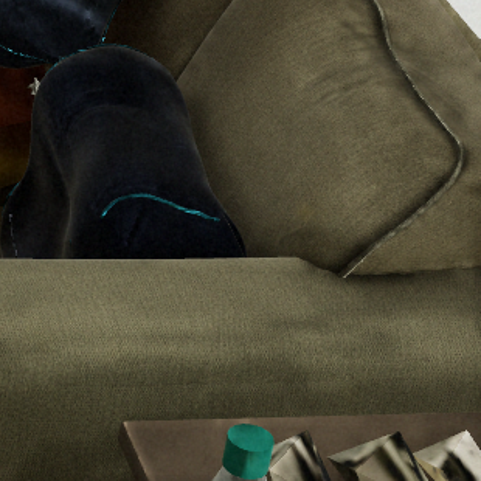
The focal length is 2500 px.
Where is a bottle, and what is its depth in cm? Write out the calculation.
Position in the image: (249, 447)
Edges: (223, 450), (269, 460)
Apparent size = sqrt((269 - 223)^2 + (460 - 450)^2) = 47 px
True size: about 4.1 cm
Distance from the camera = focal length * true size / apparent size = 2500 * 4.1 / 47 = 218.1 cm
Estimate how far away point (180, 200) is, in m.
2.665
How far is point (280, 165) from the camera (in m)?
2.750
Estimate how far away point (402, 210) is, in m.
2.577
